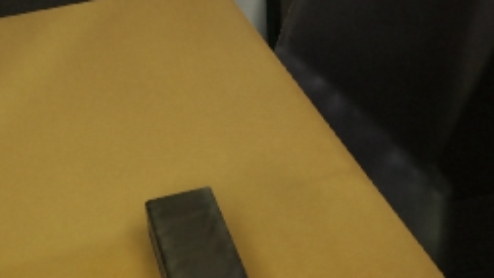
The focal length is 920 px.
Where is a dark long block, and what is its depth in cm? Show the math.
Position in the image: (202, 231)
Opposite edges: (159, 265), (234, 243)
Size in the image = √((234 − 159)² + (265 − 243)²) = 78 px
Physical size ≈ 5.4 cm
Distance from the camera = focal length × physical size ÷ size in the image = 920 × 5.4 ÷ 78 = 63.7 cm
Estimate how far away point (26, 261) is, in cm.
68.2
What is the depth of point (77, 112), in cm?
86.1
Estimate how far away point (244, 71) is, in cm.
89.3
